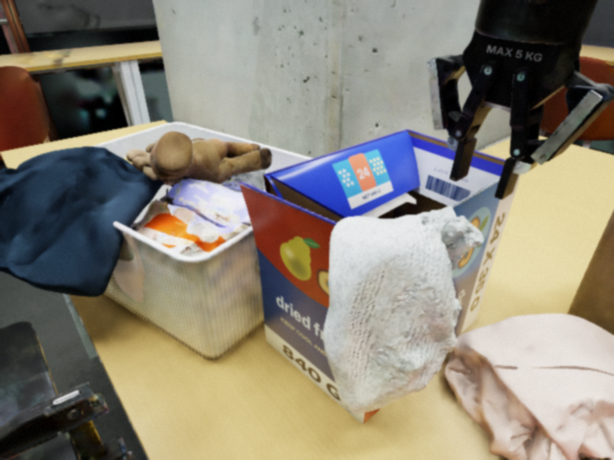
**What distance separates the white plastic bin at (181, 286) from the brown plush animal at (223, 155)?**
8.1 inches

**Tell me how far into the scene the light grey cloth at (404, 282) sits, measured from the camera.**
12.0 inches

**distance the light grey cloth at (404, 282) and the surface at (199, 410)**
11.2 inches

